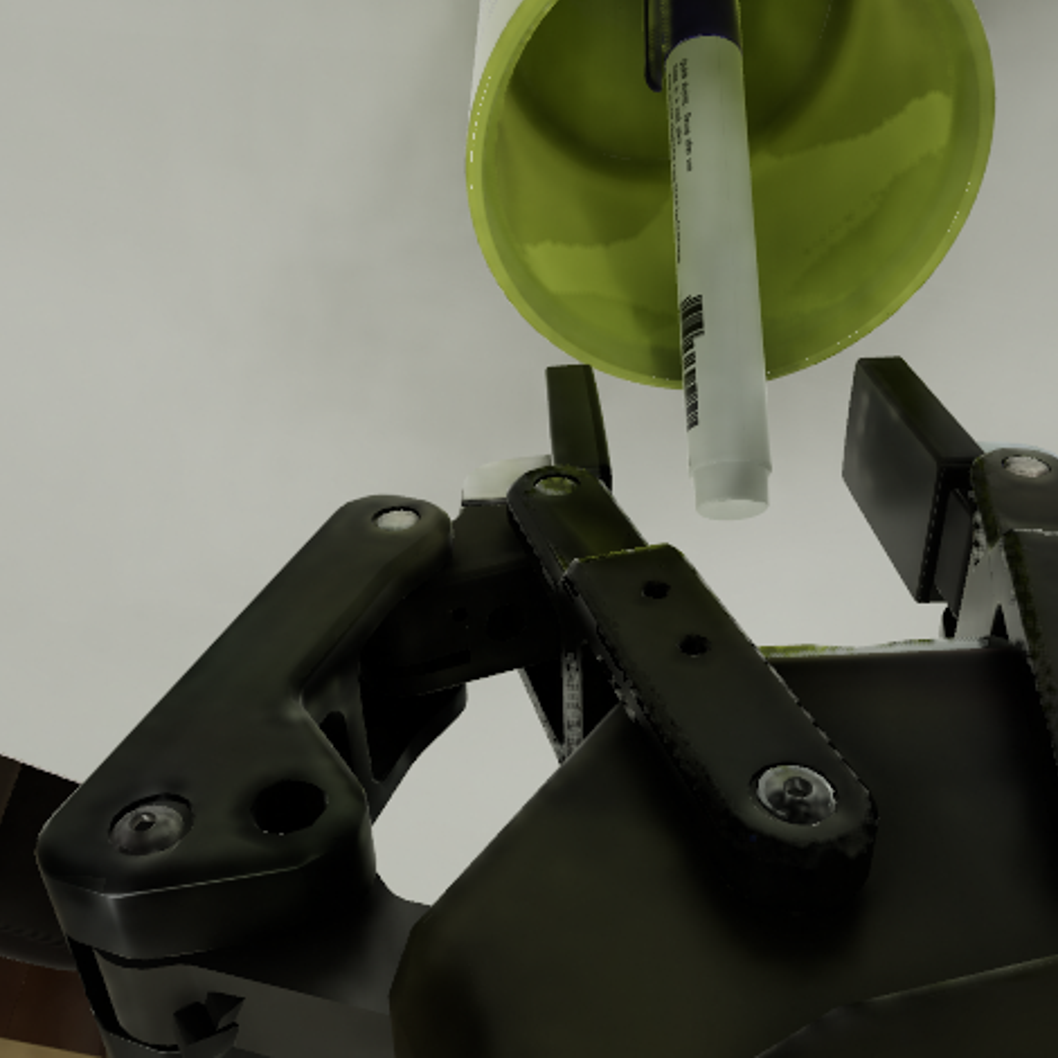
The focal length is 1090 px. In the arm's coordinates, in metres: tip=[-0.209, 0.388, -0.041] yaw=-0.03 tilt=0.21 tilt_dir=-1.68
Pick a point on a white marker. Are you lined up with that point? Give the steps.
White marker: pixel (705, 73)
Going straight down, the gripper lands at: (699, 332)
Offset right in the picture: about 0.005 m
Offset up in the picture: about 0.029 m
Picture right, in the arm's axes = (cos(yaw), sin(yaw)) = (cos(-0.03), sin(-0.03)) = (1.000, -0.030)
Picture up, in the arm's axes = (-sin(yaw), cos(yaw)) = (0.030, 1.000)
Move = offset right * picture right + offset up * picture up = 0.005 * (1.000, -0.030) + 0.029 * (0.030, 1.000) = (0.006, 0.029) m
Target = tip + move = (-0.209, 0.388) + (0.006, 0.029) = (-0.203, 0.417) m
Distance to move = sqrt(0.006^2 + 0.029^2) = 0.030 m
Lined up (within 0.02 m)? 0.030 >= 0.02, so no
